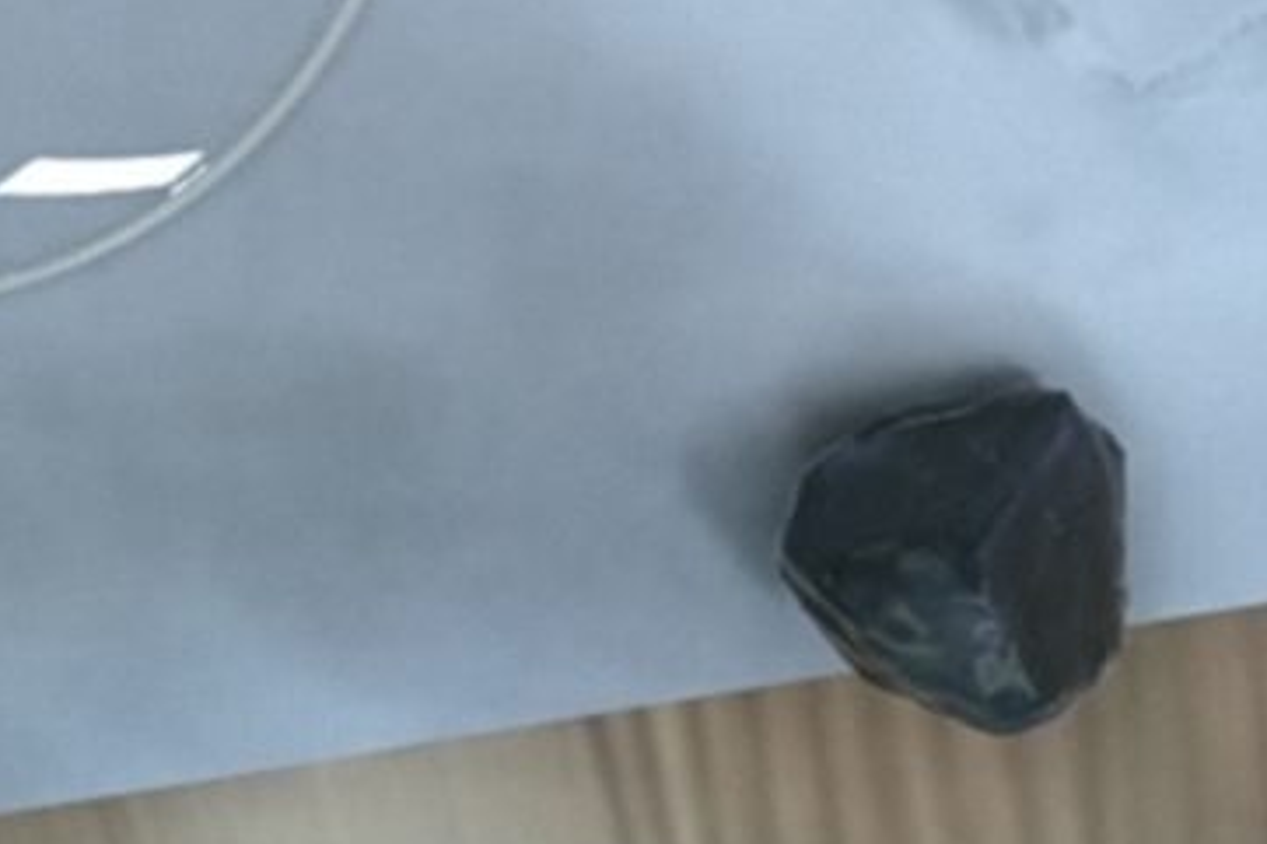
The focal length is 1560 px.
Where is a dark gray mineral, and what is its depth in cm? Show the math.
Position in the image: (918, 527)
Endpoints: (780, 566), (1126, 557)
Apparent size = √((1126 − 780)² + (566 − 557)²) = 346 px
Real size ≈ 2.6 cm
Depth = focal length × real size ÷ apparent size = 1560 × 2.6 ÷ 346 = 11.7 cm
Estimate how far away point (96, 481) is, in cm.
12.4
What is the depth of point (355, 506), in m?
0.125
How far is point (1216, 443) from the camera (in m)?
0.124
